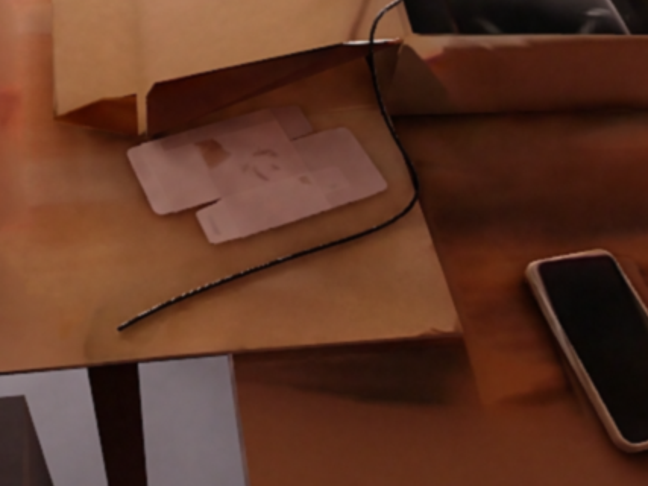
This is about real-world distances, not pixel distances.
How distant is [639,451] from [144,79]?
1.663 feet

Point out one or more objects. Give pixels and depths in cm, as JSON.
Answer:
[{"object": "phone", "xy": [609, 372], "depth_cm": 65.1}, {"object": "flattened small box", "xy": [261, 181], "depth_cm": 71.7}]

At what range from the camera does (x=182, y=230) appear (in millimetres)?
680

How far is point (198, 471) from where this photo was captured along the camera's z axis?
130.2 centimetres

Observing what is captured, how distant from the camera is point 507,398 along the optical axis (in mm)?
638

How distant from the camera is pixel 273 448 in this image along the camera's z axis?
588mm

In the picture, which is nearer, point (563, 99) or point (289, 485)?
point (289, 485)

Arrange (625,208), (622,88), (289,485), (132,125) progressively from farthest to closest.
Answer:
(622,88), (625,208), (132,125), (289,485)

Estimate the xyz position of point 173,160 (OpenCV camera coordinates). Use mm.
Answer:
(-129, -71, 718)

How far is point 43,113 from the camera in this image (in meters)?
0.733

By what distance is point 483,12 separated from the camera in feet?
2.663

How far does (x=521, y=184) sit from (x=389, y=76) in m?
0.150

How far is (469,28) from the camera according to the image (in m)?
0.798

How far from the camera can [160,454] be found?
1.307m

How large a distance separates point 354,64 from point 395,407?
1.166 feet

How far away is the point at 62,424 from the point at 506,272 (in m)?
0.862

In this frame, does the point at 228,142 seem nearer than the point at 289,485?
No

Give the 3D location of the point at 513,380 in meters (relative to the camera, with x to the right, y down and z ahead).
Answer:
(0.139, 0.101, 0.648)
